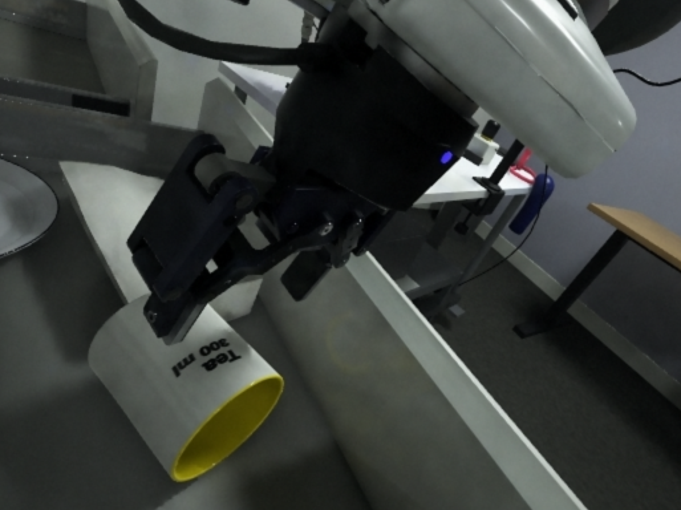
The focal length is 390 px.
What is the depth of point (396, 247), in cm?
113.4
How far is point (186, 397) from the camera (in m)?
0.218
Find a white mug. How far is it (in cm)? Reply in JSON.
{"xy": [197, 421], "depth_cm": 21.2}
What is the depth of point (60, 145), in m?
0.436
